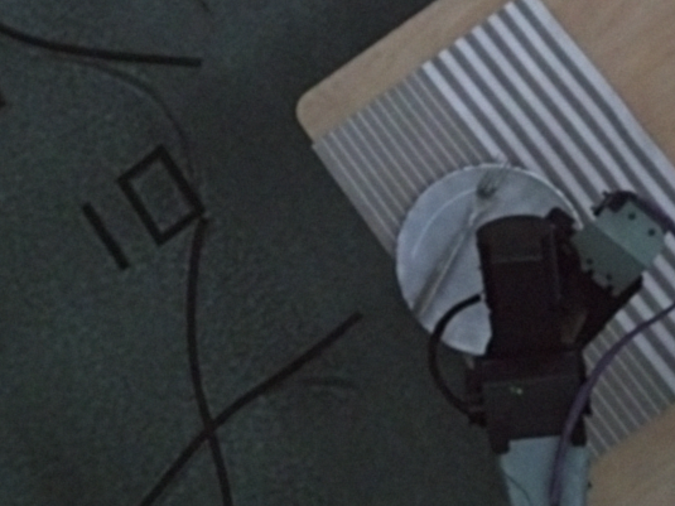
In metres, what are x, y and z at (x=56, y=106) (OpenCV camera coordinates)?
(-0.488, -0.256, 2.002)

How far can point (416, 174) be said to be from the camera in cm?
123.7

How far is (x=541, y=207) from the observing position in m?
1.197

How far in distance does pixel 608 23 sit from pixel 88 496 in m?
1.150

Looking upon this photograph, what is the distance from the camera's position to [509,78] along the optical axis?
123.4 cm

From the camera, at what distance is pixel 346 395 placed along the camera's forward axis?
1825 millimetres

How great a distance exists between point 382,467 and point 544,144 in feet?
2.468

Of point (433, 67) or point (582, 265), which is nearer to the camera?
point (582, 265)

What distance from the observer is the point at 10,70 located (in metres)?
2.029

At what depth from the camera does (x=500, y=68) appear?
123.8 cm

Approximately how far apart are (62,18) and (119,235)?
0.413 meters

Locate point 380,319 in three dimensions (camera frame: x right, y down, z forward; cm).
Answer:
(7.0, 10.7, 183.4)

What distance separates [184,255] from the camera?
1.913 meters

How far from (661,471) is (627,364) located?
0.111 metres

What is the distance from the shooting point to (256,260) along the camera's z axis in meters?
1.889

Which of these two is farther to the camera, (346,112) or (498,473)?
(346,112)
